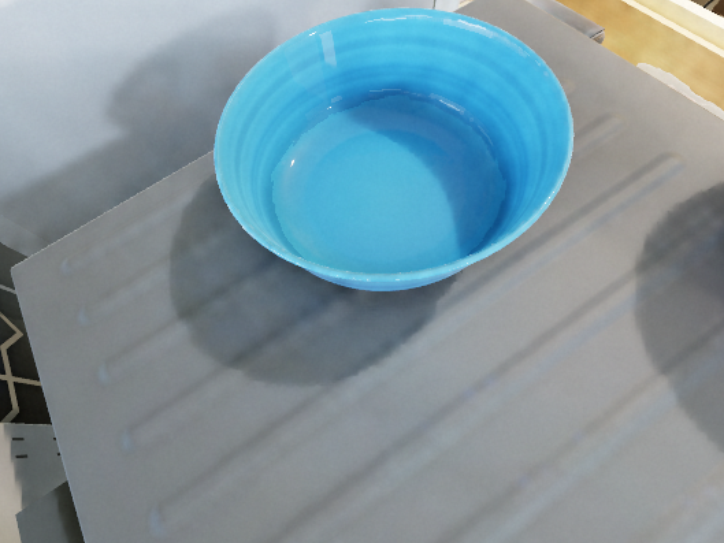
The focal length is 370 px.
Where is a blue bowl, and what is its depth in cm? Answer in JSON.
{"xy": [388, 199], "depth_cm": 15.5}
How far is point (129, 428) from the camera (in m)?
0.134
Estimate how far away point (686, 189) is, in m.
0.144
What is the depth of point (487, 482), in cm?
11.4
